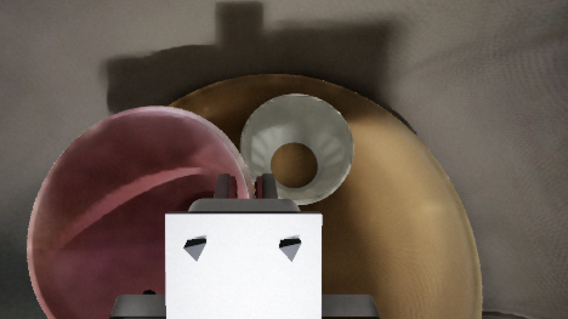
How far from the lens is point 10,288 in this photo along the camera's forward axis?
25.1 cm

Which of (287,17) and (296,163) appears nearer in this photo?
(287,17)

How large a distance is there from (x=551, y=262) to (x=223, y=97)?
9.45 inches

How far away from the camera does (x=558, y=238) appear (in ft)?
0.86

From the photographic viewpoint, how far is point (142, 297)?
9.4 cm

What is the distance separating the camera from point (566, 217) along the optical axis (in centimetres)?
25.5

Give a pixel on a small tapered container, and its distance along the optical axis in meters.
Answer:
(263, 125), 0.249 meters

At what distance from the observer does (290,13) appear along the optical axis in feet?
0.72

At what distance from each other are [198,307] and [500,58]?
0.720 feet

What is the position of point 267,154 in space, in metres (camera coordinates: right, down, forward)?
(-0.013, -0.005, 0.272)

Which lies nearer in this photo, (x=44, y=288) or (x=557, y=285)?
(x=44, y=288)

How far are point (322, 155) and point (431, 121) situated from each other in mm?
79

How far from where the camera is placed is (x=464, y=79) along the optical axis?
0.24 meters

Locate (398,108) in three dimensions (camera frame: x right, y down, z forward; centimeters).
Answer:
(8.0, -3.8, 27.3)

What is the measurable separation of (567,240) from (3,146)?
0.36 meters

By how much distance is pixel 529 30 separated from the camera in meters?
0.20

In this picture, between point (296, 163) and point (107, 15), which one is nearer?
point (107, 15)

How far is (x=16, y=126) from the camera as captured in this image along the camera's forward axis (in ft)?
0.71
